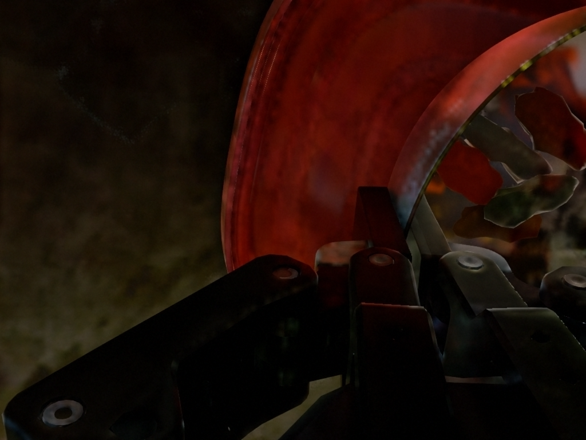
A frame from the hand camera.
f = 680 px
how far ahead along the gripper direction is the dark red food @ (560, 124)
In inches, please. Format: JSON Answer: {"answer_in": 1.4}
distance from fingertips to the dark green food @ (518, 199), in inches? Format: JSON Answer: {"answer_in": 2.1}
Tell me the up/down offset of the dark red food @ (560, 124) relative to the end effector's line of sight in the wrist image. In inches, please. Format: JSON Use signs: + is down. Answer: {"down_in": -0.6}
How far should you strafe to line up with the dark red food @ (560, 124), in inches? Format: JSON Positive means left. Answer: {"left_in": -2.2}
